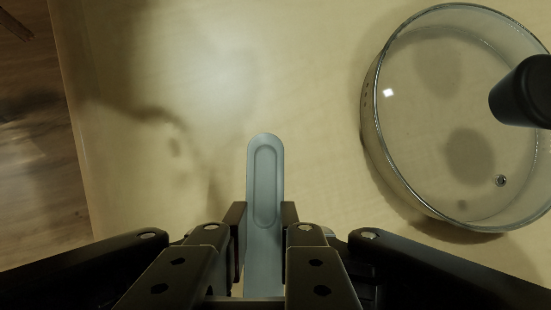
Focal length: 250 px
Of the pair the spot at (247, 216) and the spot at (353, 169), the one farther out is the spot at (353, 169).
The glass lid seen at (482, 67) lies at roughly 201 mm from the camera.
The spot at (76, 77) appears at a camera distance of 199 mm.
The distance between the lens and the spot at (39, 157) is 872 mm.
